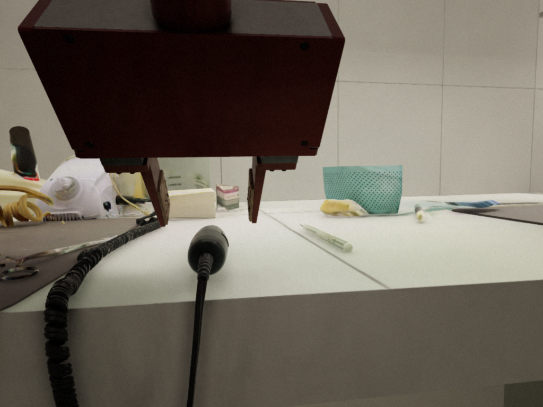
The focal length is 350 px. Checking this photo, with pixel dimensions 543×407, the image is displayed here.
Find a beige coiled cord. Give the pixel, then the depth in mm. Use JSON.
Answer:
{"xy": [23, 209], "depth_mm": 476}

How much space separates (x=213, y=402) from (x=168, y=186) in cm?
46.8

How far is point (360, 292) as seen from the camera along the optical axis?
0.215 m

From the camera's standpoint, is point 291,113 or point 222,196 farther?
point 222,196

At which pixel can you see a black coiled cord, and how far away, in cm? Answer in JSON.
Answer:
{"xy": [56, 297], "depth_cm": 18.0}

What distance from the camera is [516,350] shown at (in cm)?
23.3

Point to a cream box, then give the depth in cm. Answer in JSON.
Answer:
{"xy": [189, 203], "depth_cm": 55.5}

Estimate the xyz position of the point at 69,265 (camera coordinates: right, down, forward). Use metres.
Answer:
(-0.157, 0.048, 0.274)

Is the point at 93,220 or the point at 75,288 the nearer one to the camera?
the point at 75,288

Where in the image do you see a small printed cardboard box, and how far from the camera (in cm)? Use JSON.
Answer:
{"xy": [225, 191], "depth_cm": 65.3}

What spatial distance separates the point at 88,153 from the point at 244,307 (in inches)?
4.92

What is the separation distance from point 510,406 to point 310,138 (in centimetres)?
128.6

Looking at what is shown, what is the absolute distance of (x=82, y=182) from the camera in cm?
55.0

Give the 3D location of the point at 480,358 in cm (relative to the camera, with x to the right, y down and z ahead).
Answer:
(13.6, 10.1, 23.0)

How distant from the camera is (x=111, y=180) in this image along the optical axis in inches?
22.63

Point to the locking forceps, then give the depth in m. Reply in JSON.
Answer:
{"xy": [20, 262], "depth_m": 0.265}

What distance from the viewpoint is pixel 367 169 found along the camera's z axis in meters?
0.592

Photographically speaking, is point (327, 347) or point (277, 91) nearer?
point (277, 91)

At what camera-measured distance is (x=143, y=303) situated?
0.200 metres

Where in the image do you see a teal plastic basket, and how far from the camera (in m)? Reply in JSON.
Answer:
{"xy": [379, 189], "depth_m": 0.576}

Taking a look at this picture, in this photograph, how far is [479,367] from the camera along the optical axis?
230 millimetres

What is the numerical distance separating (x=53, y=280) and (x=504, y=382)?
0.310m

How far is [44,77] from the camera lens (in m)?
0.163
